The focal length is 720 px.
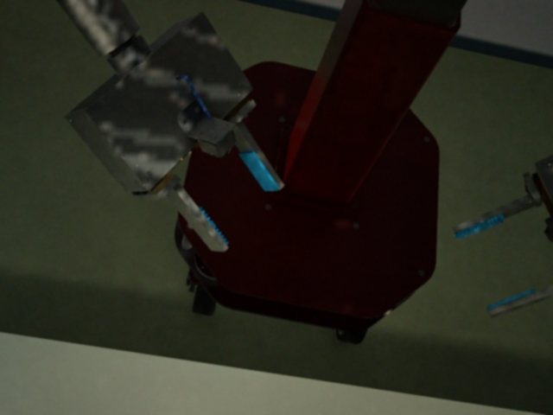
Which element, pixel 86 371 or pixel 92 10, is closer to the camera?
pixel 92 10

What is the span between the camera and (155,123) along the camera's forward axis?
597 mm

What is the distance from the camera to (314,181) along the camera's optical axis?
1356 millimetres

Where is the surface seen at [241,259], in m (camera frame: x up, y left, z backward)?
(-0.097, 0.065, -1.340)

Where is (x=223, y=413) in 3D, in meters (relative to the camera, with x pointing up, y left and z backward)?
(-0.224, 0.058, -0.783)

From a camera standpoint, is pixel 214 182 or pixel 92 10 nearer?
pixel 92 10

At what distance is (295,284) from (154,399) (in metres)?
0.593

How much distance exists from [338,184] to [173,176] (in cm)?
76.9

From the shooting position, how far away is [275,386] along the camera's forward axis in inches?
31.75

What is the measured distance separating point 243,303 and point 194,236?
0.554ft

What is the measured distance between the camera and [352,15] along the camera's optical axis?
3.324 feet

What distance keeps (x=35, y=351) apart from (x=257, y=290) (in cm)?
59.1

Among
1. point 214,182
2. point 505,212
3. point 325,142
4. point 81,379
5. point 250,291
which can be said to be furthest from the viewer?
point 214,182

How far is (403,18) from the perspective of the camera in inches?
37.63

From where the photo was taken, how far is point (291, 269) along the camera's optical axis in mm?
1351

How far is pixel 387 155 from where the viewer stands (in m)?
1.508

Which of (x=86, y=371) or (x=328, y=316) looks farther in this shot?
(x=328, y=316)

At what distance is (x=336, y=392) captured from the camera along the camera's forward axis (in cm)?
81.8

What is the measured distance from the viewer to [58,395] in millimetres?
758

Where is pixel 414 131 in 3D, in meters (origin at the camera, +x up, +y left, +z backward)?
(0.162, -0.296, -1.548)

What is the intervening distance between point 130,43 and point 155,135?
0.079m

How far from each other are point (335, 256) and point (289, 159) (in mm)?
207

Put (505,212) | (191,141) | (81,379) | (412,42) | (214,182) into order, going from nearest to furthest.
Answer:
(191,141), (505,212), (81,379), (412,42), (214,182)
